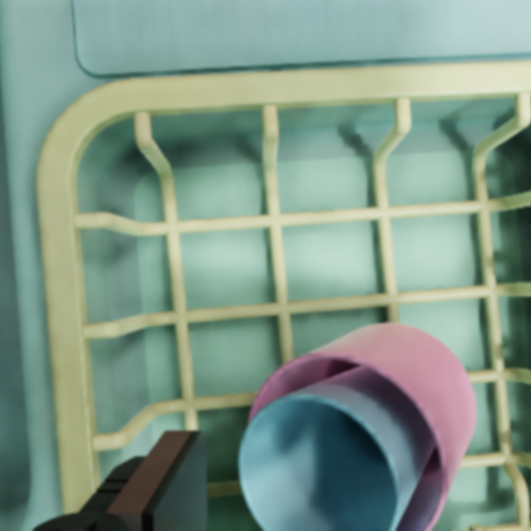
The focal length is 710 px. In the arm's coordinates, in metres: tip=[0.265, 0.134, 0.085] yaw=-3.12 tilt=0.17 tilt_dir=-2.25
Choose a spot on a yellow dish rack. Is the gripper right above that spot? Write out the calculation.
Yellow dish rack: at (55, 235)
Spot straight below the gripper: (340, 417)
Gap right in the picture ≈ -0.068 m
Gap up in the picture ≈ 0.048 m
Picture right, in the arm's axes = (cos(yaw), sin(yaw)) = (cos(-3.12), sin(-3.12)) = (-1.000, -0.022)
Picture up, in the arm's axes = (-sin(yaw), cos(yaw)) = (0.022, -1.000)
Move = gap right × picture right + gap up × picture up = -0.068 × (-1.000, -0.022) + 0.048 × (0.022, -1.000) = (0.069, -0.047) m
New position = tip + move = (0.265, 0.134) + (0.069, -0.047) = (0.334, 0.087) m
Length of the move = √(0.069² + (-0.047)²) = 0.083 m
Lined up (within 0.02 m)? 0.083 ≥ 0.02, so no
